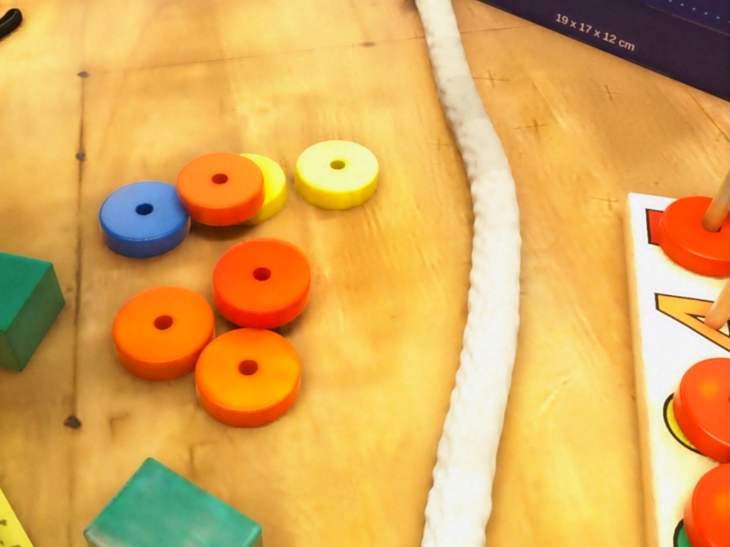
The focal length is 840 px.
The yellow ring at pixel 341,174 is approximately 36 mm in width.
The orange ring at pixel 259,362 has a width of 36 mm.
To grasp the red ring at pixel 254,281, the gripper must open about 35 mm.
Measured from the camera, the red ring at pixel 254,281 is 307 mm away.
